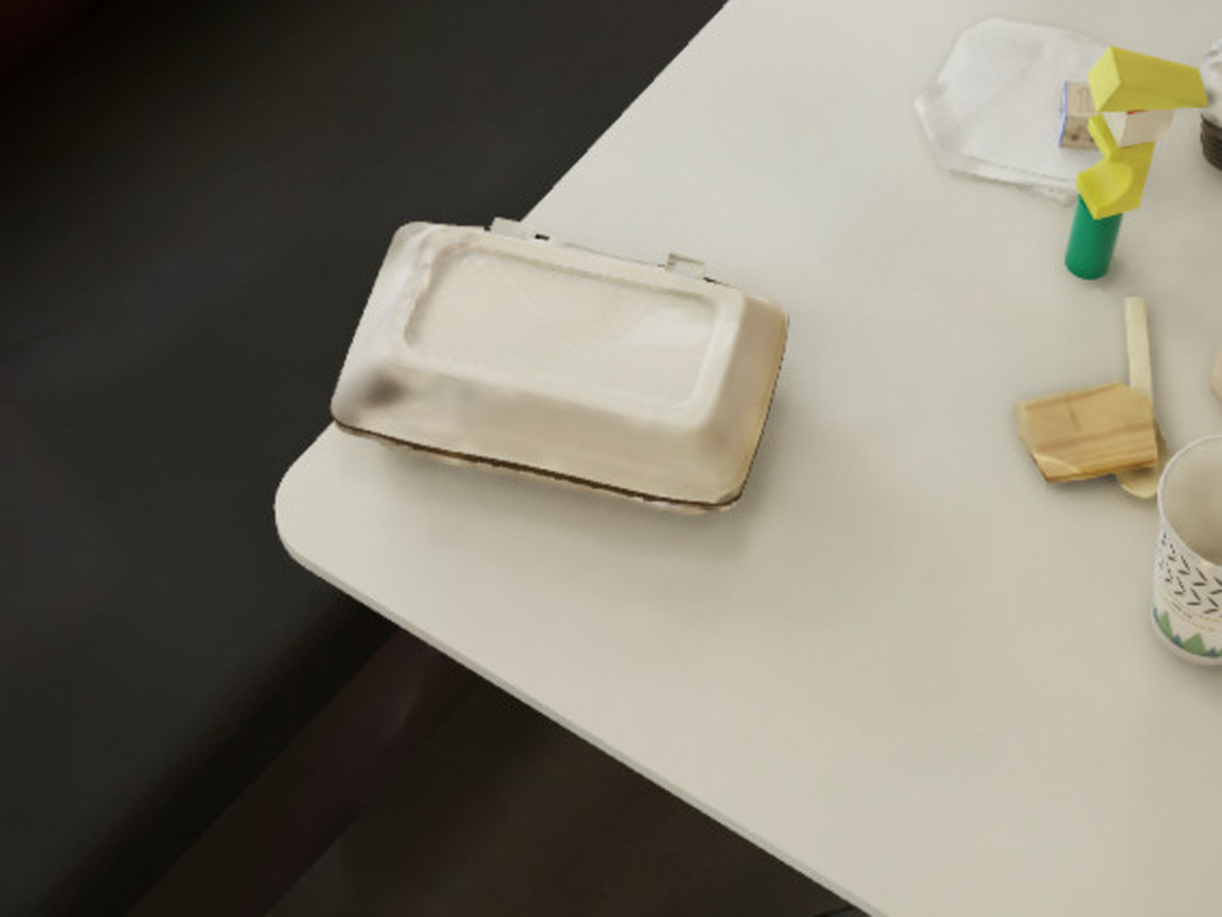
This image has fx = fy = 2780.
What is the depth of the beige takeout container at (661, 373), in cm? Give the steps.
Real size: about 23.0 cm
Opposite edges: (363, 315), (770, 403)
Size in the image = sqrt((770 - 363)^2 + (403 - 315)^2) = 416 px
Depth = focal length * real size / size in the image = 2780 * 23.0 / 416 = 153.7 cm
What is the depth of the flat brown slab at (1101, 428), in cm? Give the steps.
Real size: about 7.5 cm
Opposite edges: (1024, 444), (1152, 419)
Size in the image = sqrt((1152 - 1024)^2 + (444 - 419)^2) = 130 px
Depth = focal length * real size / size in the image = 2780 * 7.5 / 130 = 160.4 cm
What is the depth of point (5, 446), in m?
1.848
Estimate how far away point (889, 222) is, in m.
1.682
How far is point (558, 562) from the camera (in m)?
1.518
